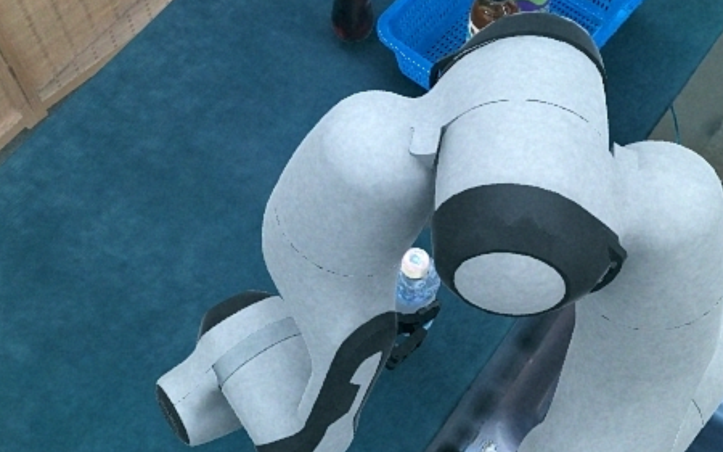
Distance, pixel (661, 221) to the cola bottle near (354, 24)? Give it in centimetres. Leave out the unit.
88.0
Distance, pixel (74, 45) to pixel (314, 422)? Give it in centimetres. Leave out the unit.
168.0
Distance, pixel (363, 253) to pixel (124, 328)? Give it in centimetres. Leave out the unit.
67.6
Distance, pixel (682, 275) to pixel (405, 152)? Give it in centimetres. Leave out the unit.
19.9
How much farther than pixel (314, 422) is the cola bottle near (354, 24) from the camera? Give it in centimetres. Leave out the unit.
59.9
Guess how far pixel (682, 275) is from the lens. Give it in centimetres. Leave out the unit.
63.9
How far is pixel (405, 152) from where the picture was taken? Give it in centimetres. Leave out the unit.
63.2
